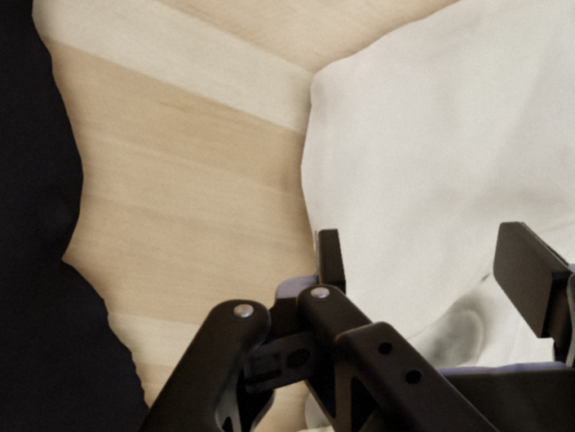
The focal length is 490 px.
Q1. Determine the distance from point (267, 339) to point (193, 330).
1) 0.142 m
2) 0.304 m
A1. 1) 0.142 m

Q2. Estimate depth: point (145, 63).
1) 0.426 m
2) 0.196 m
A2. 2) 0.196 m

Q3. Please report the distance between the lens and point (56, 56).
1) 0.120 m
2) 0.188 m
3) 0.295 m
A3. 2) 0.188 m

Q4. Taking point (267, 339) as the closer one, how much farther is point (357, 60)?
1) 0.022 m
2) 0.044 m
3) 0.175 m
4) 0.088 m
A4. 4) 0.088 m

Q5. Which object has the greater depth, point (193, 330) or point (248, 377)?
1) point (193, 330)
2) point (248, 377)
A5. 1) point (193, 330)

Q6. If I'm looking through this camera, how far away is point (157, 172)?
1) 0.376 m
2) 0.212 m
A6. 2) 0.212 m

